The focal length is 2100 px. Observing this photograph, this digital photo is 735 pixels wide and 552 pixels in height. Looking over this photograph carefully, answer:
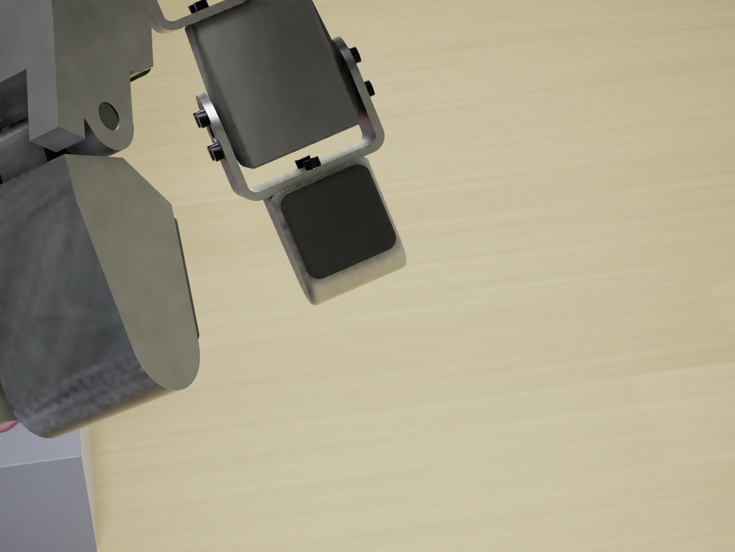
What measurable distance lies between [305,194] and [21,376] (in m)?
0.204

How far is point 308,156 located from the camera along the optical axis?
49.3 centimetres

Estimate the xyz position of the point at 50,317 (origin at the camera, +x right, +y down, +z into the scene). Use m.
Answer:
(-0.041, 0.005, 0.272)

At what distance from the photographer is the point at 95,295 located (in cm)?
26.8

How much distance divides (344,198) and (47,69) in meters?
0.209

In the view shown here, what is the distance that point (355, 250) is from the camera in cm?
47.8

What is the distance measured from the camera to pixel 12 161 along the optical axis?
0.279 metres

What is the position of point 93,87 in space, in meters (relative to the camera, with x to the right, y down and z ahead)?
(-0.036, -0.025, 0.275)

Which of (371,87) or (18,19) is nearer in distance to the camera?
(18,19)

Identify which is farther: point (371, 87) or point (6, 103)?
point (371, 87)

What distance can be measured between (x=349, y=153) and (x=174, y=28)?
1.92 inches

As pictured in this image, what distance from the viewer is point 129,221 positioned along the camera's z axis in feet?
0.899

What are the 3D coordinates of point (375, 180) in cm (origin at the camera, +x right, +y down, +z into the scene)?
(0.2, -2.2, 48.2)

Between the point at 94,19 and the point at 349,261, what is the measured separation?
203 mm

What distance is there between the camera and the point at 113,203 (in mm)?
272

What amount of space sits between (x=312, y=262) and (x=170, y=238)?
19.7 cm

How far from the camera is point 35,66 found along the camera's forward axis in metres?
0.273

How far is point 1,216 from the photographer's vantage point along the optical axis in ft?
0.897

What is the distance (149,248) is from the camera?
276mm

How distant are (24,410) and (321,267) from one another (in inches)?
8.03
